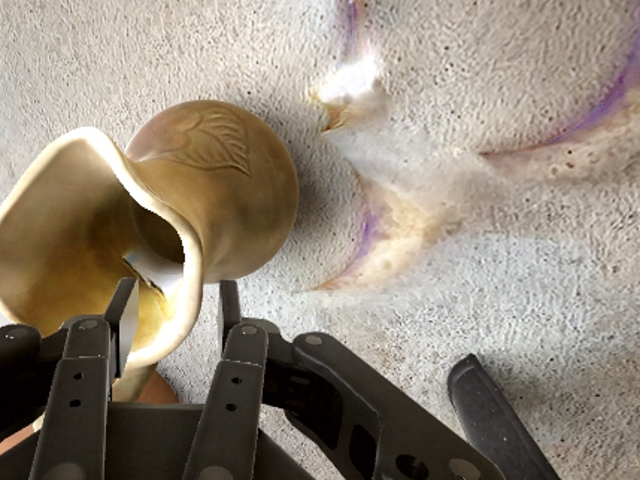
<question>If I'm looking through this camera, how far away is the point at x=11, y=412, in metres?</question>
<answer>0.097 m</answer>
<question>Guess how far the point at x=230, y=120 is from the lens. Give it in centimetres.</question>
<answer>31.3 cm</answer>
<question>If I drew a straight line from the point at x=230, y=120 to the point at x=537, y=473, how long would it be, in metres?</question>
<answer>0.343 m</answer>
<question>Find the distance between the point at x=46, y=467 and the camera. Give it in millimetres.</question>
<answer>59 mm</answer>
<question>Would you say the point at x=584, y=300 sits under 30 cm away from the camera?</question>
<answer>no</answer>
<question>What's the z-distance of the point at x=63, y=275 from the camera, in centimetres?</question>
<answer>22.0 cm</answer>
